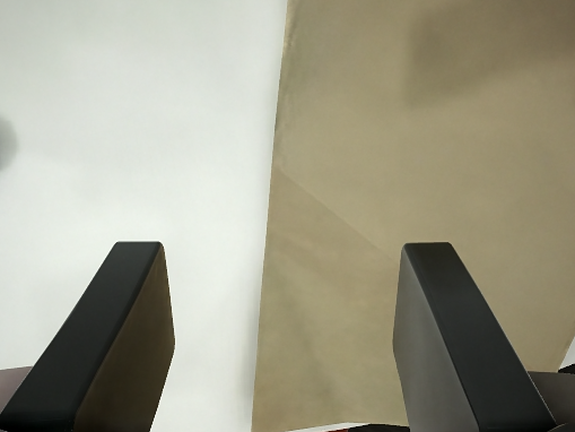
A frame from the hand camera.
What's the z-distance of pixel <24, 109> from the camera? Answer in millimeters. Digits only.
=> 143
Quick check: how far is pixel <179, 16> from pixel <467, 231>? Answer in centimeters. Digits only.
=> 10.3
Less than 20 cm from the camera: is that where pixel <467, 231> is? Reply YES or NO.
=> YES
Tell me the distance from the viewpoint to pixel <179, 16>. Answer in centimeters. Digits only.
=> 13.3
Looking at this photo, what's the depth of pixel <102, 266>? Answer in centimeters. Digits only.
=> 7.1
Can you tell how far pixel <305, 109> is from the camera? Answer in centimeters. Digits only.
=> 14.1
